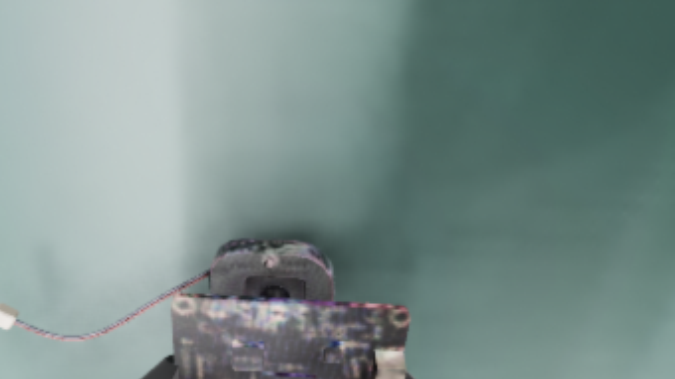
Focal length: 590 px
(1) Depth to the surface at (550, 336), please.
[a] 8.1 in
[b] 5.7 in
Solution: b
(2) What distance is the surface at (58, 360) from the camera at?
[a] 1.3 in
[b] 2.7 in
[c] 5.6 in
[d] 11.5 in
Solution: c
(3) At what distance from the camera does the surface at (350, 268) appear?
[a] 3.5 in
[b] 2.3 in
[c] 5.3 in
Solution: c
